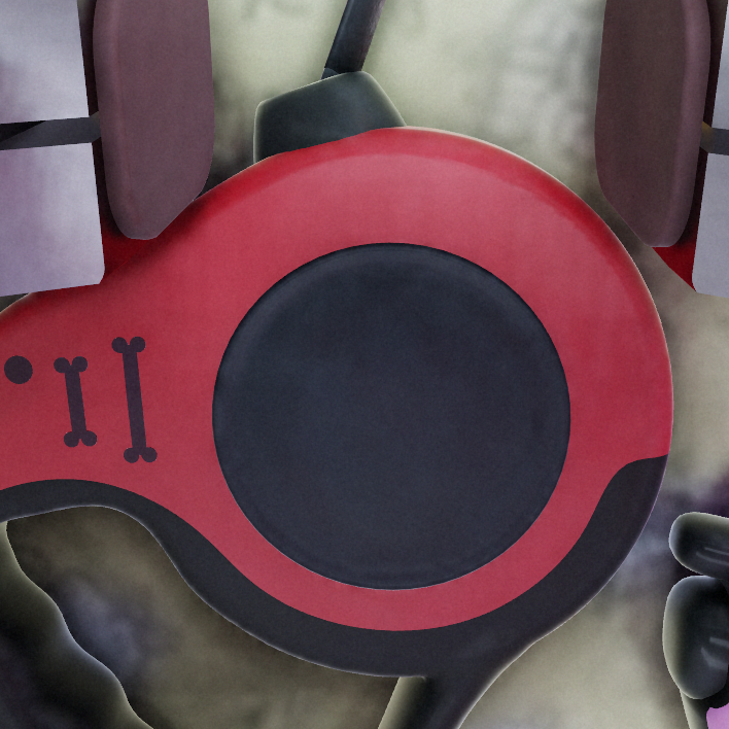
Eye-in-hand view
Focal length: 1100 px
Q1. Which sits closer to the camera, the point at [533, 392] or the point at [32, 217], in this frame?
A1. the point at [32, 217]

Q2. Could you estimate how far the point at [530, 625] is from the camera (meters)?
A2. 0.152 m

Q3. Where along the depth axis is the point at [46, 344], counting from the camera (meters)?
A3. 0.147 m

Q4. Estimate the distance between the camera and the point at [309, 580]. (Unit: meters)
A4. 0.151 m

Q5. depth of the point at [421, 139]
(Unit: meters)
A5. 0.139 m

